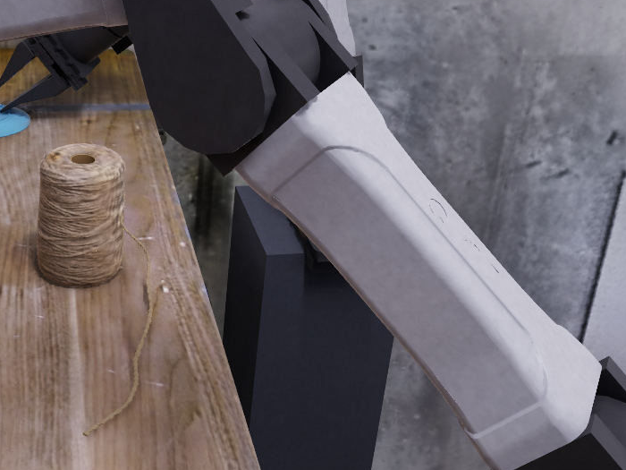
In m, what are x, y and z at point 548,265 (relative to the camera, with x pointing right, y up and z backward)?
(0.417, -0.052, -1.716)

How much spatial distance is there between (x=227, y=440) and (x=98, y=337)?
14.8 centimetres

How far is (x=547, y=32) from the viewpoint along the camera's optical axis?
4.881 ft

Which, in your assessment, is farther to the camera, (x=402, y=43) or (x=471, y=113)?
(x=471, y=113)

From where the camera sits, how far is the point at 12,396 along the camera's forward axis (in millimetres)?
662

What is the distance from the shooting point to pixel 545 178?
1623 millimetres

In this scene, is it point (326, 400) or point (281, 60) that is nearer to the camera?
point (281, 60)

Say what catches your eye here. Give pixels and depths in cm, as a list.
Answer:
- tan twine spool (86, 237): 76.2 cm

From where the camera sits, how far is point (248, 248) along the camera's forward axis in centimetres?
94.2

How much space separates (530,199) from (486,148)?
0.139 meters

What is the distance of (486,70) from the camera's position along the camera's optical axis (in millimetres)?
1491

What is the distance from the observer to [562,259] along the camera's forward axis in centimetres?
171.7

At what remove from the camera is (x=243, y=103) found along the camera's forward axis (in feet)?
1.382

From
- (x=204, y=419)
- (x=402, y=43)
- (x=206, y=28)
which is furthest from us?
(x=402, y=43)

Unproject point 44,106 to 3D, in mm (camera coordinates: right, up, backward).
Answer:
(-320, 152, -1110)

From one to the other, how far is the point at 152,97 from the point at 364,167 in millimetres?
104

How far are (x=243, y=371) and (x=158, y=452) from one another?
1.158 feet

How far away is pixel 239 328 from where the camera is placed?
0.996 metres
